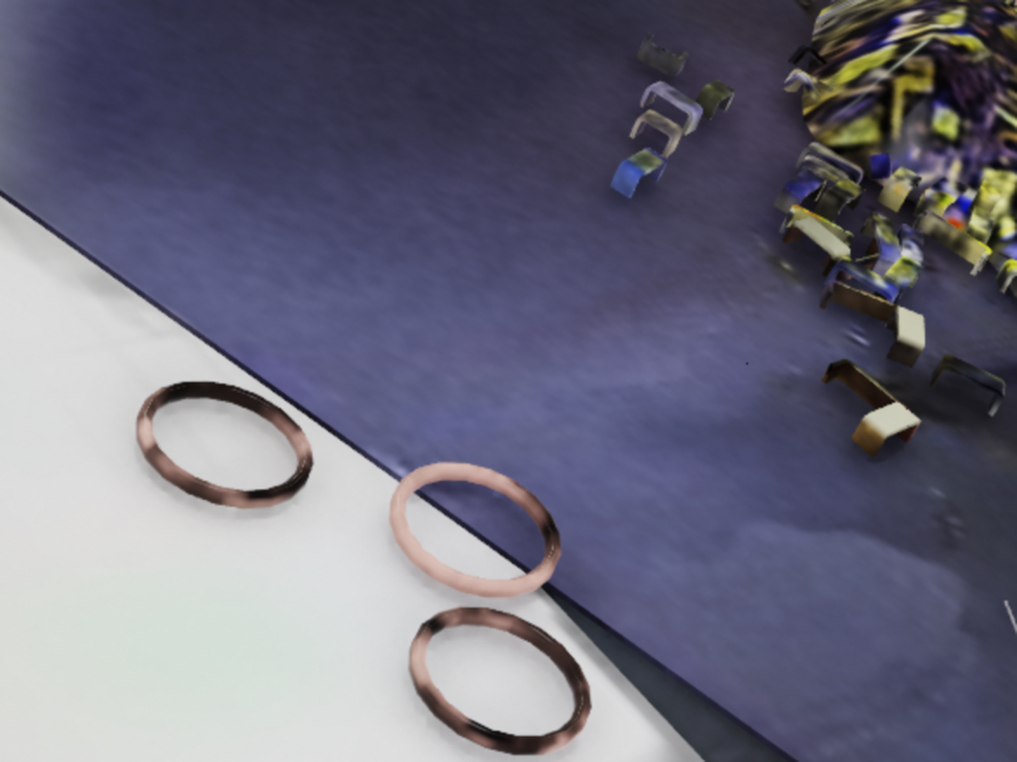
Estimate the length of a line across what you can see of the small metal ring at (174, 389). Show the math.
True size ≈ 2.3 cm
Edge pixels: (138, 412), (308, 476)
Apparent size = sqrt((308 - 138)^2 + (476 - 412)^2) = 182 px
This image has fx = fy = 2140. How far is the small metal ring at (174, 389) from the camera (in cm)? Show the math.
Distance from the camera = focal length * true size / apparent size = 2140 * 2.3 / 182 = 27.0 cm
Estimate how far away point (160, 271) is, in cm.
30.9
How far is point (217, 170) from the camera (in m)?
0.34
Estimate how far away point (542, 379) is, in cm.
32.4
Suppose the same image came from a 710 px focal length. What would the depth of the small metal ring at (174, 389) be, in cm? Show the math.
Distance from the camera = focal length * true size / apparent size = 710 * 2.3 / 182 = 9.0 cm
